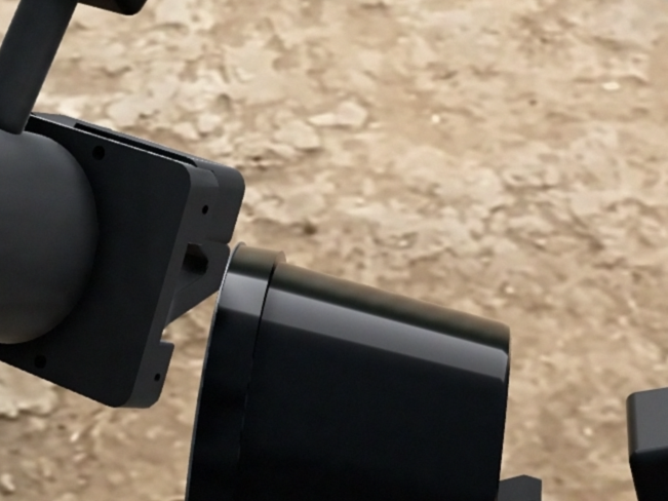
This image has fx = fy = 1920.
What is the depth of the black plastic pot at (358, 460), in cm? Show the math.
Actual size: about 9.4 cm
Edge pixels: (189, 455), (498, 490)
Apparent size = sqrt((498 - 189)^2 + (490 - 455)^2) = 311 px
Distance = focal length * actual size / apparent size = 1920 * 9.4 / 311 = 58.0 cm
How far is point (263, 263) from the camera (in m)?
0.618
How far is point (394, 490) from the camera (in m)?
0.578
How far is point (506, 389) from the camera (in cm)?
59.1
